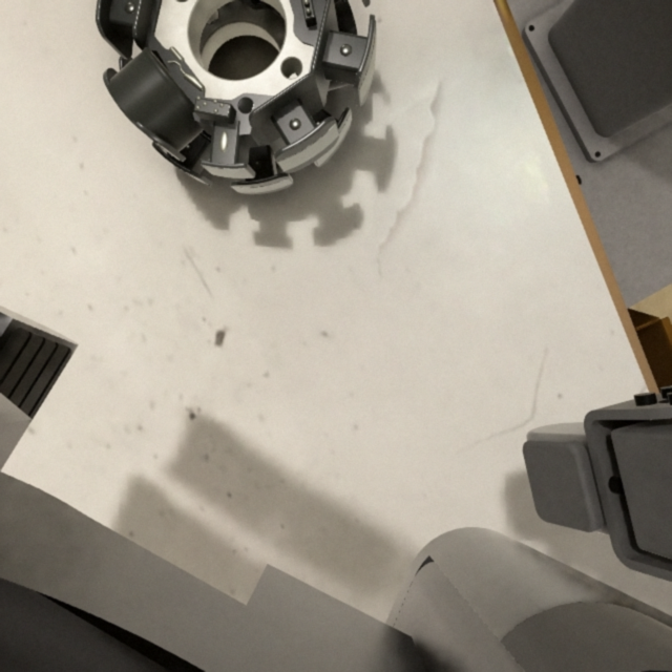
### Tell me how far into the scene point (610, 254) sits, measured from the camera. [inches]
25.0 in

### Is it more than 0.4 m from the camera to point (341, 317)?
nope

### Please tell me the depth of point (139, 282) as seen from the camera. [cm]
21.7 cm

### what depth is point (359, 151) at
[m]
0.212 m

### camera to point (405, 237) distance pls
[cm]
21.5 cm

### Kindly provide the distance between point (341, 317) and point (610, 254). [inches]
21.0 in

